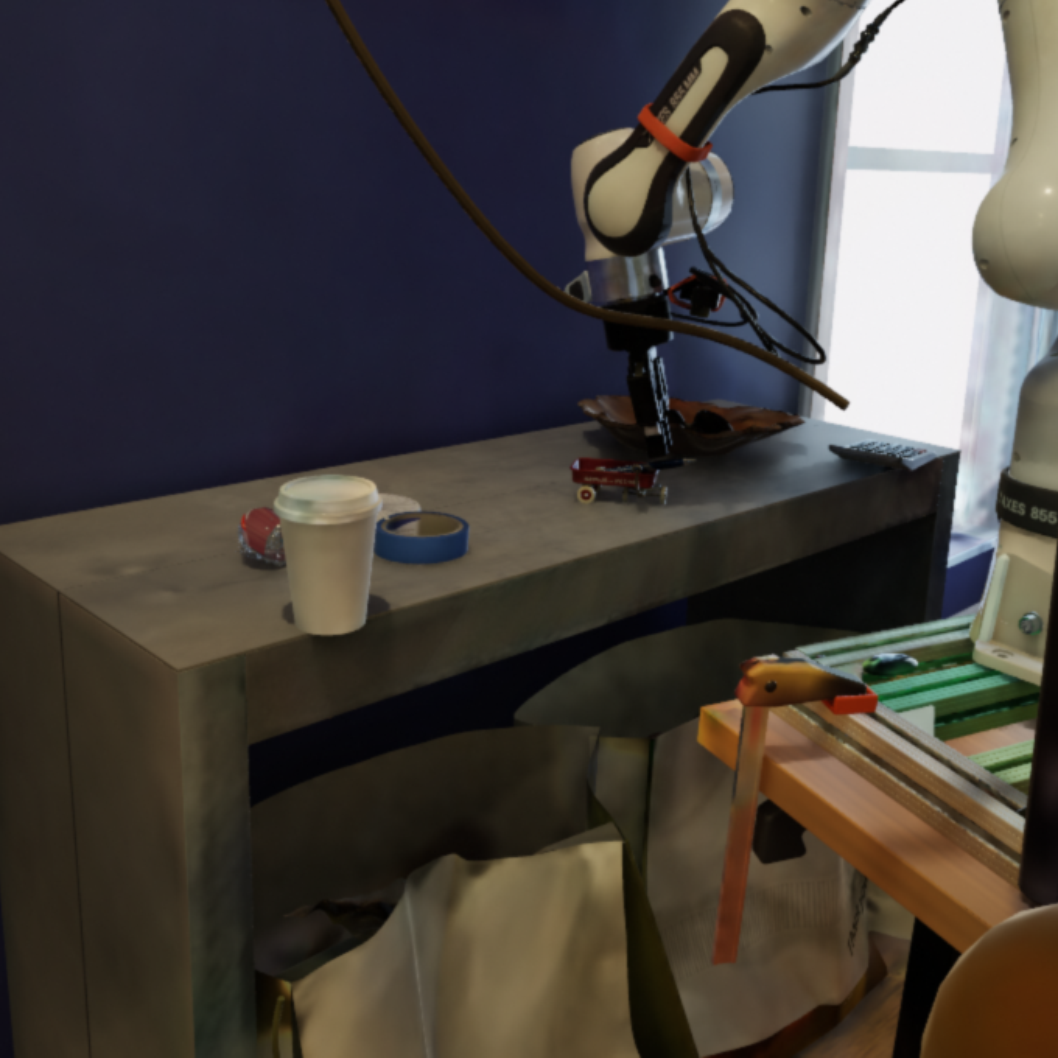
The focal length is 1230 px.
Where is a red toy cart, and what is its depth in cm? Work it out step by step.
Pixel: (590, 486)
Edge pixels: (572, 480), (656, 480)
Span in the image = 656 - 572 = 84 px
Actual span ≈ 9.7 cm
Distance = focal length · actual span / span in the image = 1230 · 9.7 / 84 = 142.0 cm
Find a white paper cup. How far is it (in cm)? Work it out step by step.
Pixel: (343, 585)
Edge pixels: (288, 577), (370, 573)
Span in the image = √((370 - 288)² + (577 - 573)²) = 82 px
Actual span ≈ 6.7 cm
Distance = focal length · actual span / span in the image = 1230 · 6.7 / 82 = 100.5 cm
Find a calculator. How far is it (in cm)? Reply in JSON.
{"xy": [856, 451], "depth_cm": 162.3}
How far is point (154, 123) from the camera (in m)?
1.301
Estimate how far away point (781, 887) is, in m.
1.649
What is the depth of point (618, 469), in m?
1.417
